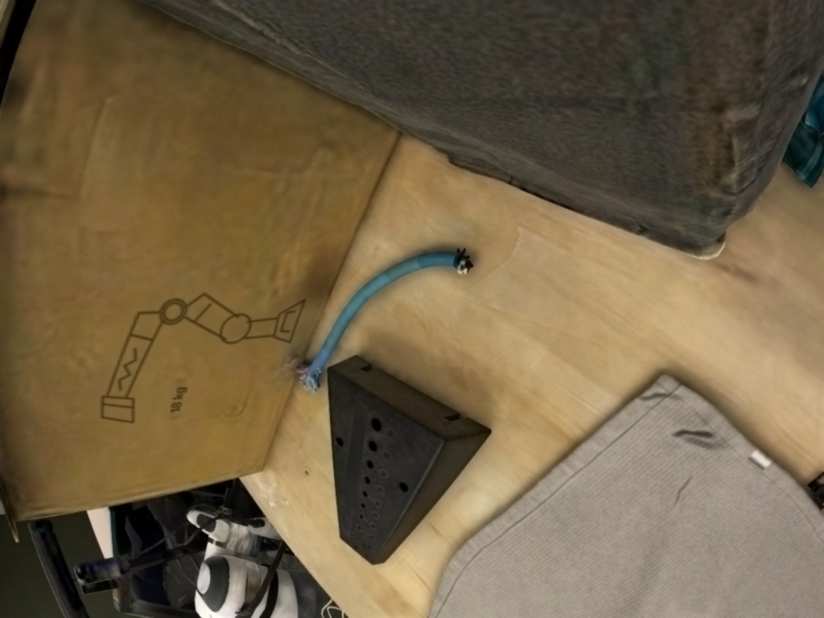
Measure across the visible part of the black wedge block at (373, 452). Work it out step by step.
Real span ≈ 12.1 cm
Opposite edges: (329, 418), (437, 502)
Span in pixels = √((437 - 329)² + (502 - 418)²) = 137 px
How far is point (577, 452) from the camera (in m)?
0.27
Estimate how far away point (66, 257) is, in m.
0.21
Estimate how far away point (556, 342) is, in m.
0.29
